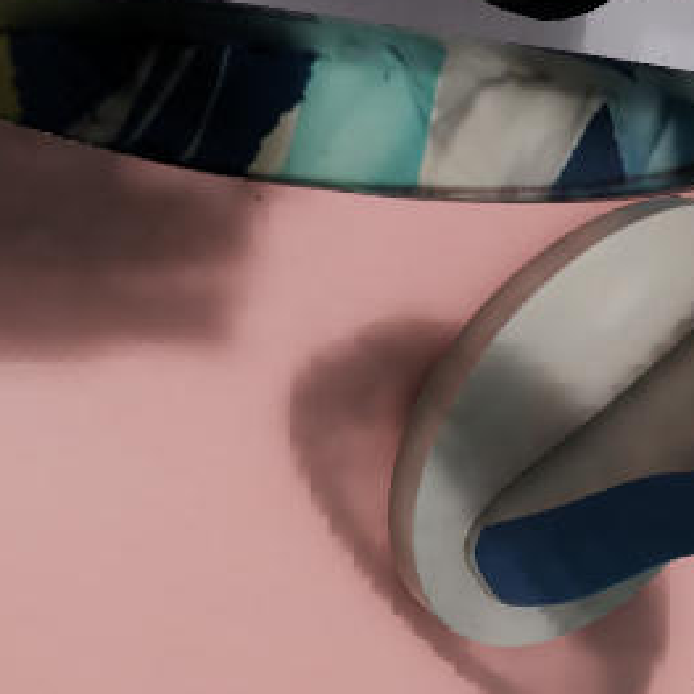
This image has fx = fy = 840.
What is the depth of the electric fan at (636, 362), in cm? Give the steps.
Physical size ≈ 13.9 cm
Edge pixels: (606, 213), (676, 559)
Size in the image = √((676 − 606)² + (559 − 213)²) = 353 px
Depth = focal length × physical size / size in the image = 840 × 13.9 / 353 = 33.1 cm
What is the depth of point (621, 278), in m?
0.34
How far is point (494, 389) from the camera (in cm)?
32.9
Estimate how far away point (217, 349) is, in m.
0.30
